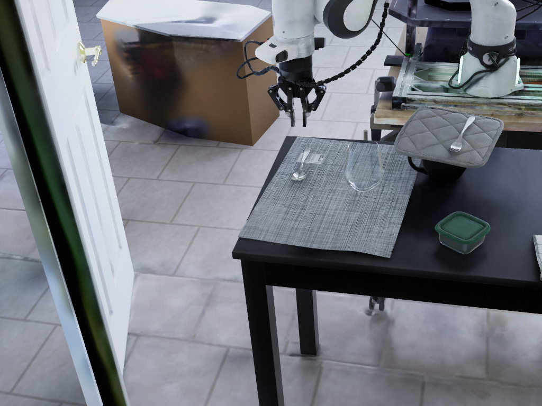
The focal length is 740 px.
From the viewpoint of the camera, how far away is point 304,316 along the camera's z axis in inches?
86.71

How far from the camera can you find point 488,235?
1.521 meters

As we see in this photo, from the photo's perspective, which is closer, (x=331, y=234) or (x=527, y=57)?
(x=331, y=234)

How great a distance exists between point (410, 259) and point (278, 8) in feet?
1.944

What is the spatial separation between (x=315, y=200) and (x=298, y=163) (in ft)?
0.553

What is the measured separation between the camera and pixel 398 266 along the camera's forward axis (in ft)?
4.791

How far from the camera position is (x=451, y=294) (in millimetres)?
1480

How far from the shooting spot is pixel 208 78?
328.9cm

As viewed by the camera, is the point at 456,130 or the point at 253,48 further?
the point at 253,48

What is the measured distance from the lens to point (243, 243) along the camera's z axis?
156.3cm

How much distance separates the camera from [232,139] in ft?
11.250

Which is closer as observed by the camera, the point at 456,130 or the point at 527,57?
the point at 456,130

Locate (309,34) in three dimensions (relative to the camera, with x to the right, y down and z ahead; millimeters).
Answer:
(83, -364, 1586)

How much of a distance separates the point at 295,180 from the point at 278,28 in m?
0.358

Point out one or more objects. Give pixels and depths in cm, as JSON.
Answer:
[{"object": "grey pot holder", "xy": [439, 132], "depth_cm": 164.5}, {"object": "clear stemless glass", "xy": [359, 153], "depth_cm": 169.6}]

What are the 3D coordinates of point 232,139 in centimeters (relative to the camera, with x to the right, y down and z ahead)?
(-18.1, -29.6, 342.7)

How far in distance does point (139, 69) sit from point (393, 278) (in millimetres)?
2340

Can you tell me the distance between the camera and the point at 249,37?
3.170m
